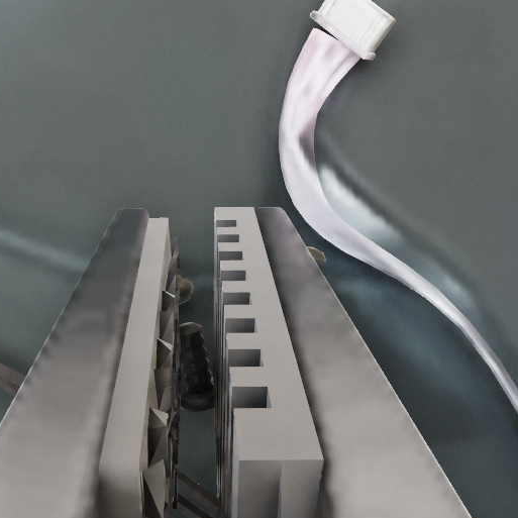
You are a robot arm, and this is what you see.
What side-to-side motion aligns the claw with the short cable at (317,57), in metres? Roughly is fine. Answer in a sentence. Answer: I need to move sideways to line up with the short cable at (317,57), and the move is 0.02m right.
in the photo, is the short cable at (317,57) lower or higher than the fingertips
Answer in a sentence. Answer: The short cable at (317,57) is higher in the photo.
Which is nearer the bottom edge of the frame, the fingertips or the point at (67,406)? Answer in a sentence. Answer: The point at (67,406) is nearer the bottom of the frame than the fingertips.
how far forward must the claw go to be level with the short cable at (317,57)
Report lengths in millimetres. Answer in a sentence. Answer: Projected onto the approach axis, the distance from the fingertips to the short cable at (317,57) comes to 56mm.
